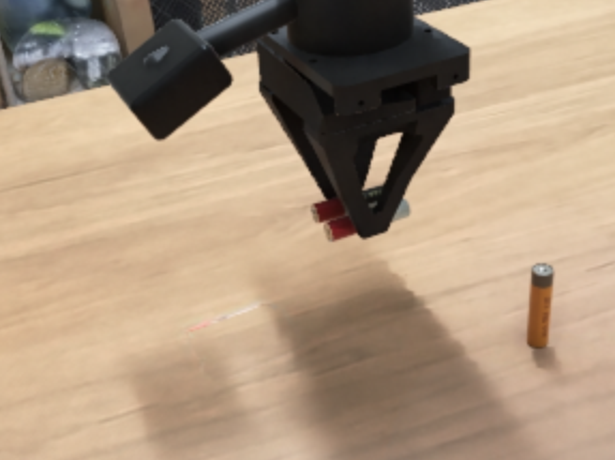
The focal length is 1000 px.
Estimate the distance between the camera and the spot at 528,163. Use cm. 62.6 centimeters
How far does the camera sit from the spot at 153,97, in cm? 39.7 centimeters
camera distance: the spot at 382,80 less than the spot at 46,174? Yes
